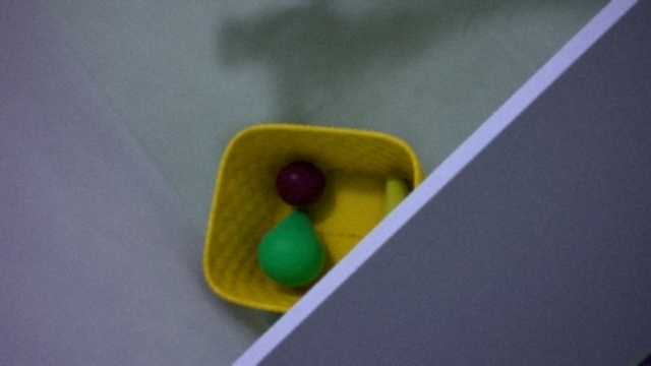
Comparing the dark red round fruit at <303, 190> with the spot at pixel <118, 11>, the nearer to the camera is the dark red round fruit at <303, 190>.
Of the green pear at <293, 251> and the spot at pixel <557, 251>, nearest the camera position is the spot at pixel <557, 251>.
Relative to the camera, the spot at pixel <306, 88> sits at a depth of 1.3 metres.
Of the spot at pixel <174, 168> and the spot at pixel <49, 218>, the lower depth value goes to the spot at pixel <49, 218>.
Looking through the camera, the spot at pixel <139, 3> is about 1.4 metres away.
